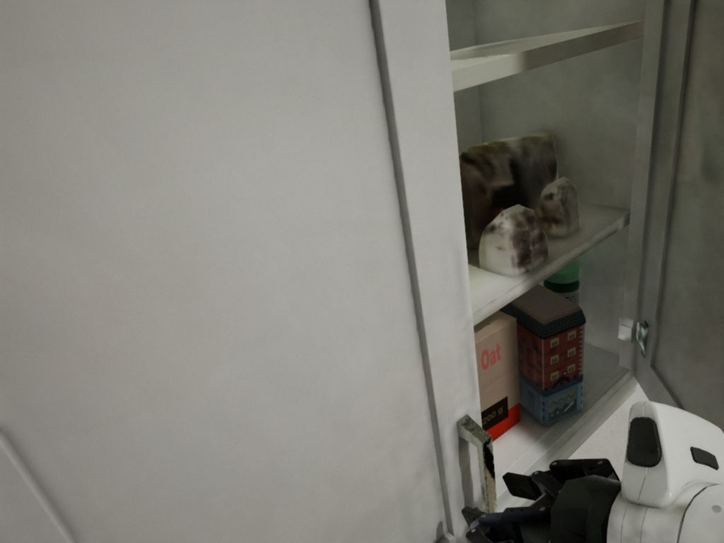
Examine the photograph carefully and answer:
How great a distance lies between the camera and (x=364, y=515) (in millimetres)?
412

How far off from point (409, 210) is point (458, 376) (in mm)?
174

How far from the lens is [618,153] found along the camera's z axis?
63.8cm

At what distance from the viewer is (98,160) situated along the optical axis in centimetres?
22.4

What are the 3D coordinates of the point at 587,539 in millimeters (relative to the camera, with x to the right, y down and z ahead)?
(147, 176, 306)

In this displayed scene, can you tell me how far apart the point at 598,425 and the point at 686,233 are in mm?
323

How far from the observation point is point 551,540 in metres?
0.333

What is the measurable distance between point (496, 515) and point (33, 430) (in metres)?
0.348

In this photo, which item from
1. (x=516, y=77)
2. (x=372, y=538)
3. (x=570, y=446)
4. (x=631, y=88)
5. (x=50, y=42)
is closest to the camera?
(x=50, y=42)

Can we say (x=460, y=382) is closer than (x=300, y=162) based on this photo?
No

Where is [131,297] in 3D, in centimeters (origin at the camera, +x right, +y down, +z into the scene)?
(-12.3, 1.4, 24.9)

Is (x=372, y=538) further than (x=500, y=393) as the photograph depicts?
No

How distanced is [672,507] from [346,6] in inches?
13.60

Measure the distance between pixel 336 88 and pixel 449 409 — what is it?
29.7 centimetres

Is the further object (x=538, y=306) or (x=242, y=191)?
(x=538, y=306)

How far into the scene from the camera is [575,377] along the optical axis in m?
0.644

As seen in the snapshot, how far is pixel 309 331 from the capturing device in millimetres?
325

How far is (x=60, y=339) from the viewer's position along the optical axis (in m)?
0.234

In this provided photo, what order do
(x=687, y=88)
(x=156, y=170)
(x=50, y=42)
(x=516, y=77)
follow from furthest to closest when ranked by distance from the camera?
1. (x=516, y=77)
2. (x=687, y=88)
3. (x=156, y=170)
4. (x=50, y=42)

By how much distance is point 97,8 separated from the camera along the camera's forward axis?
21.0 centimetres

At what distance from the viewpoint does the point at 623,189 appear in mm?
652

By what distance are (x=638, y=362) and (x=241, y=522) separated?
0.636m

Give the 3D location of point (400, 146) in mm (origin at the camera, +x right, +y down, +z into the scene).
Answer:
(26, -86, 320)
